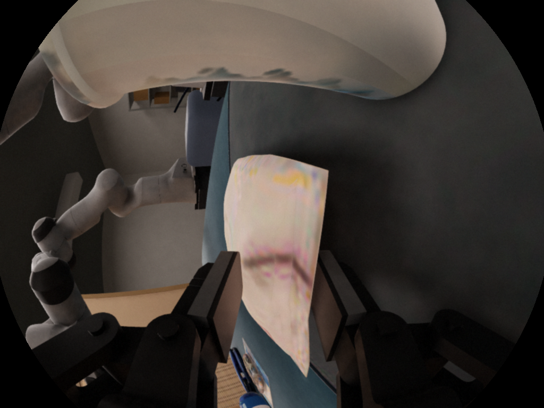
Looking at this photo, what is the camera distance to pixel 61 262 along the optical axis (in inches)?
7.36

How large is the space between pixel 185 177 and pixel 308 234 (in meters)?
0.682

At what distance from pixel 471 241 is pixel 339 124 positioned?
0.070m

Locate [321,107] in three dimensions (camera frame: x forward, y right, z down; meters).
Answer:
(0.085, 0.024, -0.048)

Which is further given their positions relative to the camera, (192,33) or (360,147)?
(360,147)

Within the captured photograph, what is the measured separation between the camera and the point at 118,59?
0.053 feet

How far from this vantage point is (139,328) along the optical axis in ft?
0.109

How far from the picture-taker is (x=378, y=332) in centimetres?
2.9

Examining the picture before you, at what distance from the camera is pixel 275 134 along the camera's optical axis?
128mm

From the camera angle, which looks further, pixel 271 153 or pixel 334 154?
pixel 271 153

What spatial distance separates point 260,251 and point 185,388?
5.7cm

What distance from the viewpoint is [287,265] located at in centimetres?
7.0

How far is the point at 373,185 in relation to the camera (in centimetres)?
6.7

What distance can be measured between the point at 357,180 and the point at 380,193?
1.2 cm

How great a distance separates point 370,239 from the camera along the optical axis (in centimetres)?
7.0

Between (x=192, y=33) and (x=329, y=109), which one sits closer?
(x=192, y=33)

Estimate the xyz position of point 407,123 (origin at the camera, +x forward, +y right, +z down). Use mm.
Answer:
(50, 45, -27)

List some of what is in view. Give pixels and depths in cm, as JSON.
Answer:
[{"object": "white packet", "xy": [283, 221], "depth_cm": 6.5}]
